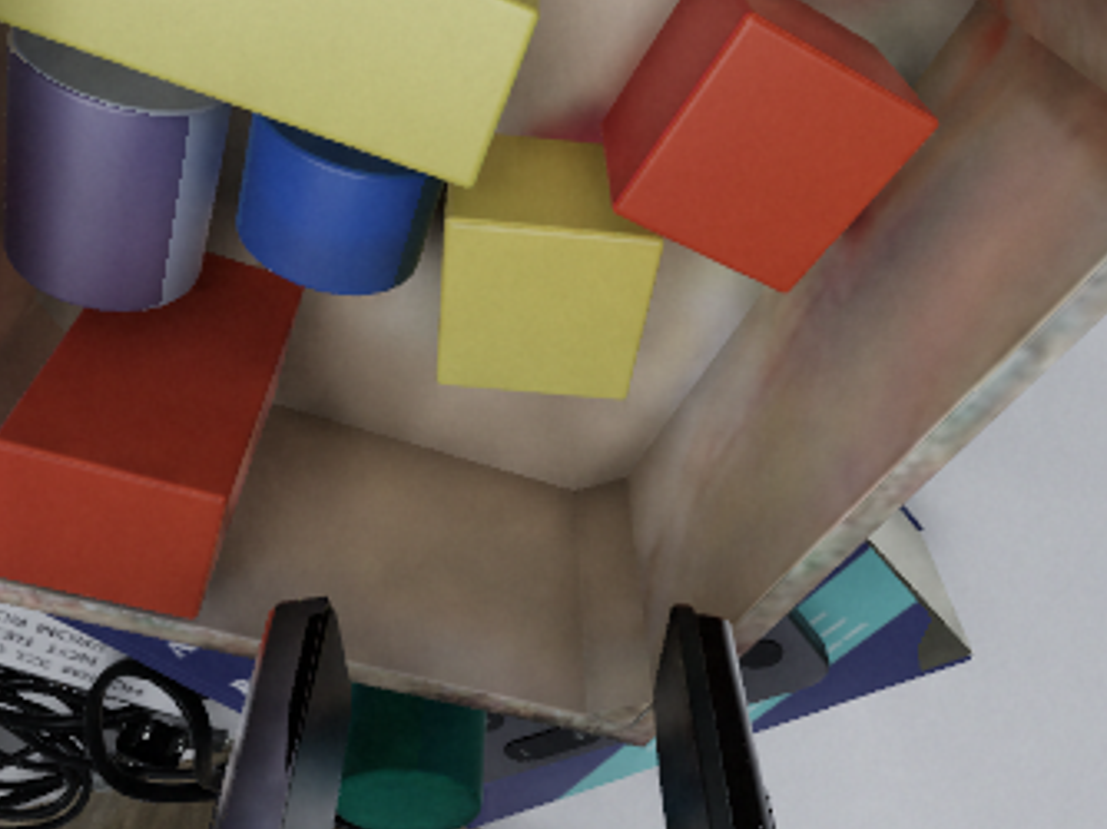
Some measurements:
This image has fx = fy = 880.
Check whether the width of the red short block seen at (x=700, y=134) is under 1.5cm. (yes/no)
No
